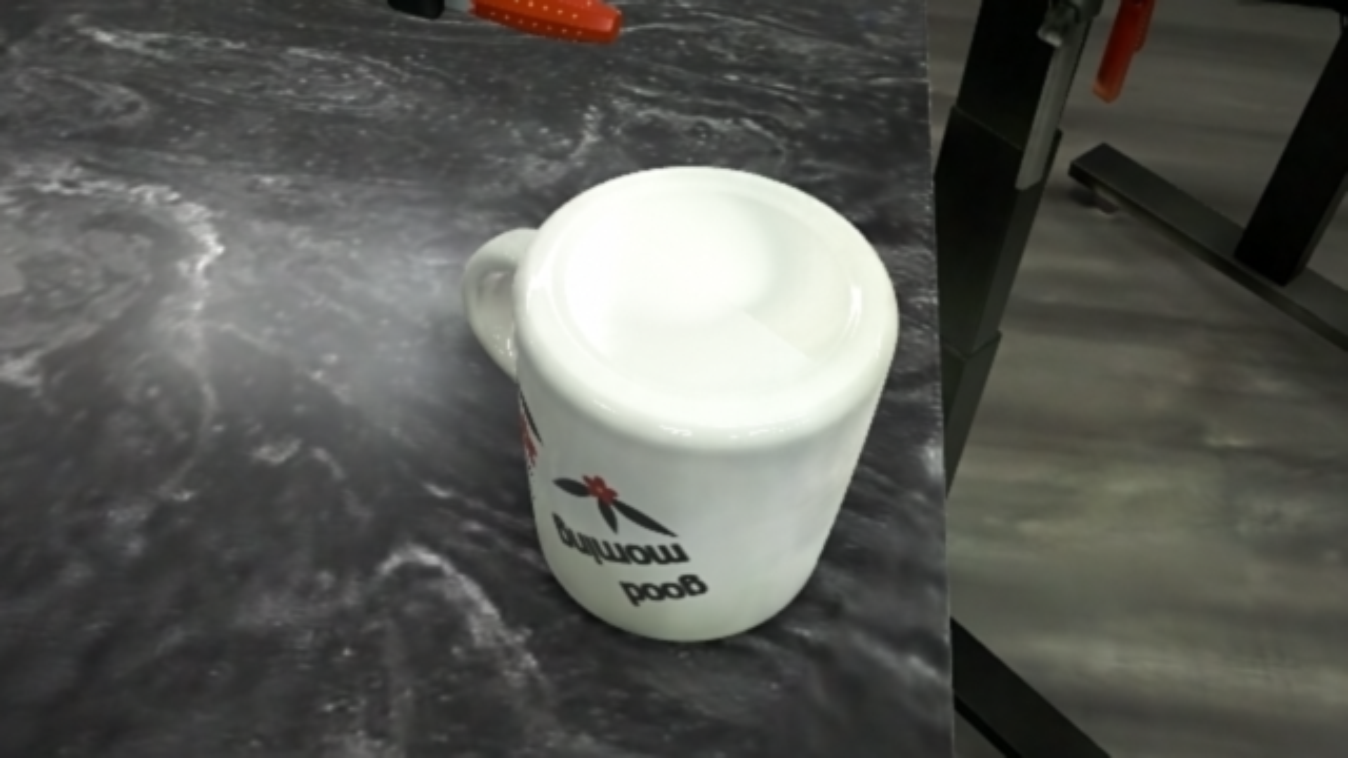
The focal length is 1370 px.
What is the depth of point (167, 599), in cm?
39.6
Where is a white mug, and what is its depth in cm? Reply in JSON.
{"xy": [656, 510], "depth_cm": 34.1}
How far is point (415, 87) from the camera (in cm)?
56.2
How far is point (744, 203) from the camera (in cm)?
37.1
